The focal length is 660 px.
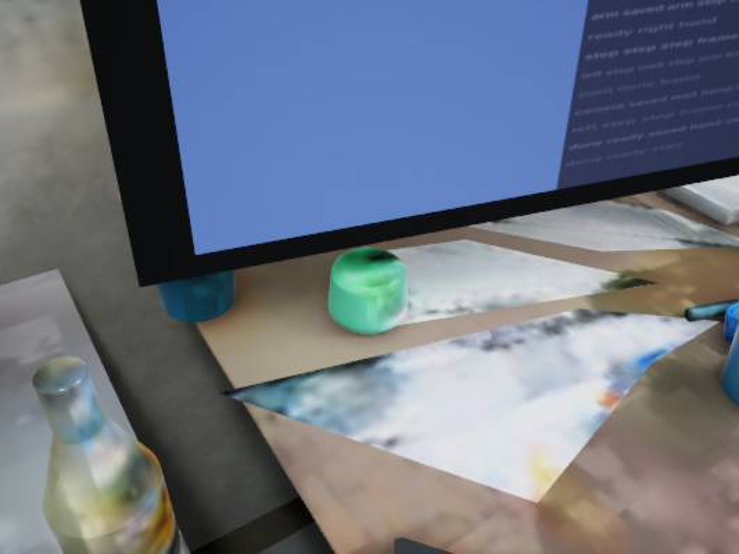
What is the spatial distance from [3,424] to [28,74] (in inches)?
13.87

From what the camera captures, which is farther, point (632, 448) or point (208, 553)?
point (208, 553)

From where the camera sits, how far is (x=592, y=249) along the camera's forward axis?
0.70 m

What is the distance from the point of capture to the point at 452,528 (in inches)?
17.49

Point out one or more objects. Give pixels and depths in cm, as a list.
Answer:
- bottle [115, 477]: 36.7 cm
- green cup [372, 274]: 57.8 cm

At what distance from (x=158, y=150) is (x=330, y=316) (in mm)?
227

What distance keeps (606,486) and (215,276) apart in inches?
13.97

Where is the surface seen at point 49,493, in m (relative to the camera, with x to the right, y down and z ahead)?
(-0.176, 0.119, 0.370)

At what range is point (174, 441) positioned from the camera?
1089 mm

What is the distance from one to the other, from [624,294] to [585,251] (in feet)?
0.24

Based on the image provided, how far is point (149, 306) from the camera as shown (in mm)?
924

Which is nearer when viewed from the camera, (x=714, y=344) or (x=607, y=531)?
(x=607, y=531)

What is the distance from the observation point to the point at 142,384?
39.01 inches

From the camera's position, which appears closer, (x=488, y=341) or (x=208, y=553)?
(x=488, y=341)

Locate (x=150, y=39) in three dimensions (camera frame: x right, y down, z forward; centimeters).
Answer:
(-13.6, -14.8, 41.7)

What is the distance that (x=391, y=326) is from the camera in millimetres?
591

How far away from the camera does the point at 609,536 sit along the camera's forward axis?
1.442ft

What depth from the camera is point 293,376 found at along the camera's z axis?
55.3 cm
